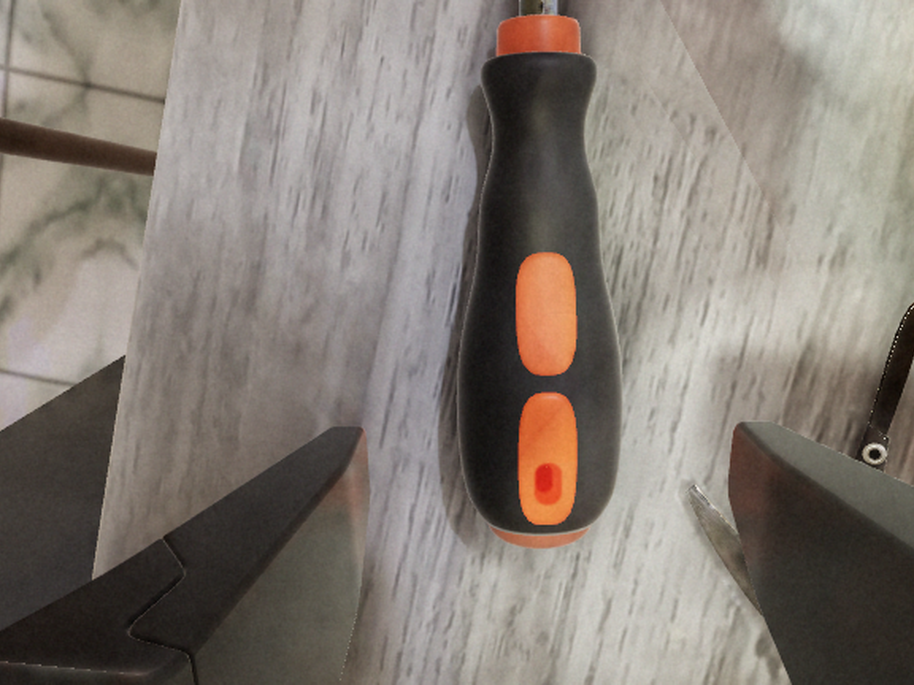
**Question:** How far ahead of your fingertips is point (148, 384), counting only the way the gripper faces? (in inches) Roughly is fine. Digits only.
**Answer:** 3

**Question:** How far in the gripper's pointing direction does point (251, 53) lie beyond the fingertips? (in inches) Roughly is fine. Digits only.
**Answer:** 3

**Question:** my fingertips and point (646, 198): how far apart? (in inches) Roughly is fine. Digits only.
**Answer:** 3

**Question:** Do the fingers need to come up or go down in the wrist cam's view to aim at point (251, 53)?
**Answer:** up

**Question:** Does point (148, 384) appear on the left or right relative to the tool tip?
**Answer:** left

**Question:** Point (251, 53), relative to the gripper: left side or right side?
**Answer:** left

